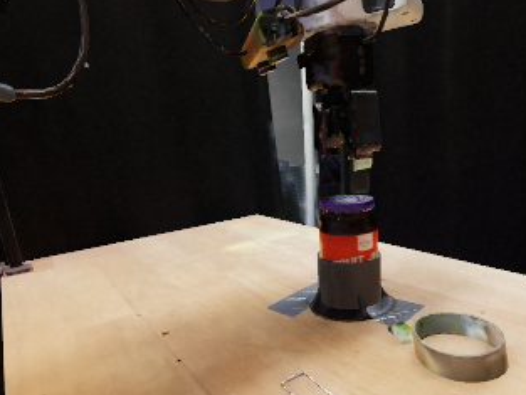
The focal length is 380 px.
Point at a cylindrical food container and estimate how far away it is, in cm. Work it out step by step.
Location: (336, 241)
Edges: (319, 235), (378, 235)
Span in pixels = 378 - 319 = 59 px
Physical span: about 6.9 cm
Depth = focal length * physical span / span in pixels = 380 * 6.9 / 59 = 44.4 cm
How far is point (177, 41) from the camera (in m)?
0.94
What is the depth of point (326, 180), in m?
0.50
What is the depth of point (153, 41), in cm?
90.9
